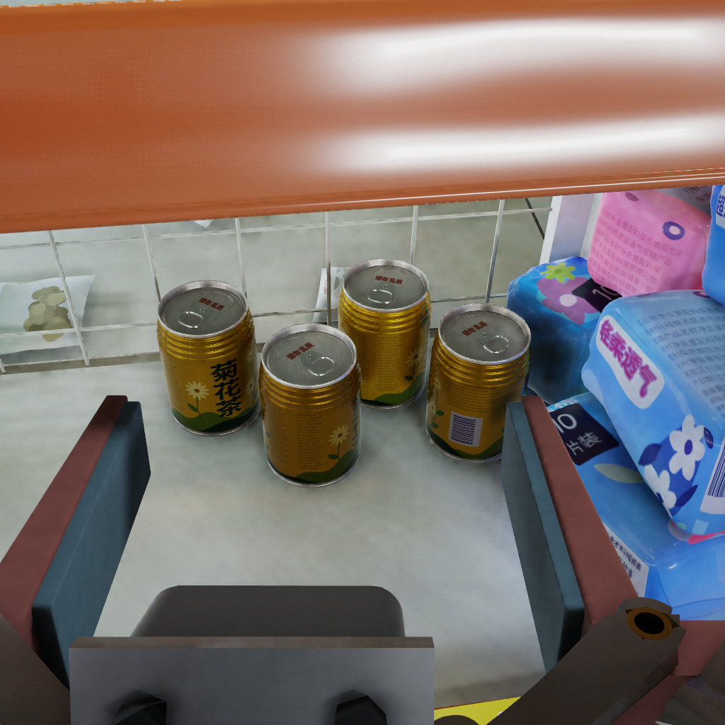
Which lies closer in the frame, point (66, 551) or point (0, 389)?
point (66, 551)

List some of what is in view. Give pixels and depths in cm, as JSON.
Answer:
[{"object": "gold can", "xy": [383, 330], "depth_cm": 55.8}, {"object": "white wire mesh", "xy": [126, 238], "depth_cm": 57.3}]

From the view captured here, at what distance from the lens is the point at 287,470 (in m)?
0.547

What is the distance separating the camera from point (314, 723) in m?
0.063

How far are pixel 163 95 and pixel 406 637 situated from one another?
13.9 cm

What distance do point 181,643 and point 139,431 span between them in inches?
4.72

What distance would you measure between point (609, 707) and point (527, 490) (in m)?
0.055

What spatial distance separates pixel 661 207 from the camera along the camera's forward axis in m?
0.496

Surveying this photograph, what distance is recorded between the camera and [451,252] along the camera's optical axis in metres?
0.742

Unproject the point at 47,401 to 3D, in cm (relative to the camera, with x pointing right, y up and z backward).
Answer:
(-22.6, -2.8, -61.2)

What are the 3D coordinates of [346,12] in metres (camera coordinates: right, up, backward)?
(-0.003, 0.072, -0.174)

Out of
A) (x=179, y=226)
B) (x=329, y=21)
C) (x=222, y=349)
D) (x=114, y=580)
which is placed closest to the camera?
(x=329, y=21)

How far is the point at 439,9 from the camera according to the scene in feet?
0.579

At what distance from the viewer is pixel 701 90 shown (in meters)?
0.188

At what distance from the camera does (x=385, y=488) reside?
0.555 meters

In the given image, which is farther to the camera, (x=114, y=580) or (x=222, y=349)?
(x=222, y=349)

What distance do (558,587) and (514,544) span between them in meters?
0.404

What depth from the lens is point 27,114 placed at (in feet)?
0.561
